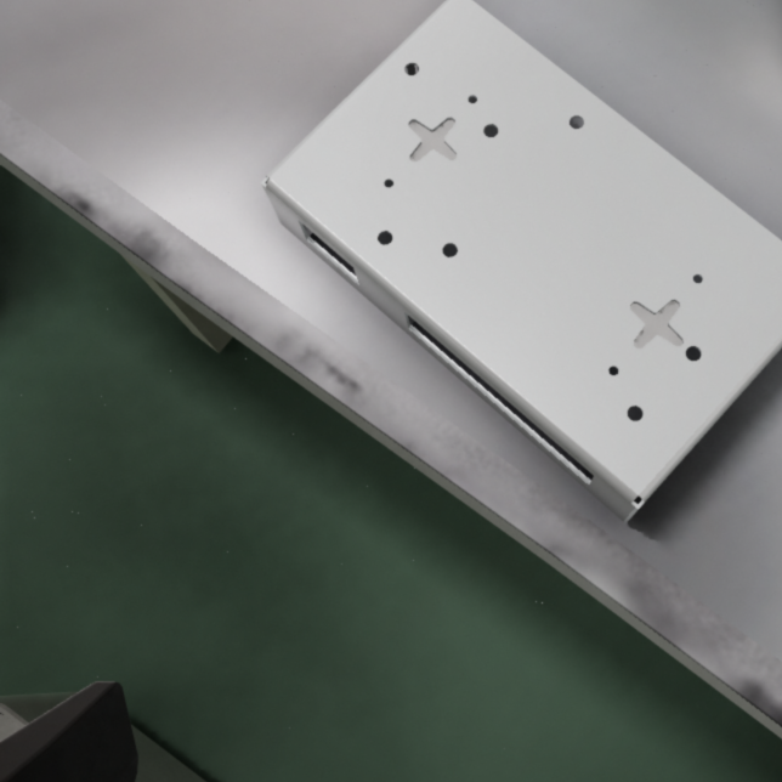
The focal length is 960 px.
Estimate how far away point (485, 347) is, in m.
0.252
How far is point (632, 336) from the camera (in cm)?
25.1
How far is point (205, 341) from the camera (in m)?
1.105
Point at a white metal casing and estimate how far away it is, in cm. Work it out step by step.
Position in the image: (579, 233)
Endpoints: (361, 82), (731, 404)
Size in pixels = sqrt((731 - 361)^2 + (404 - 82)^2) = 490 px
Physical size: about 13.5 cm
Depth = focal length * physical size / size in pixels = 960 * 13.5 / 490 = 26.4 cm
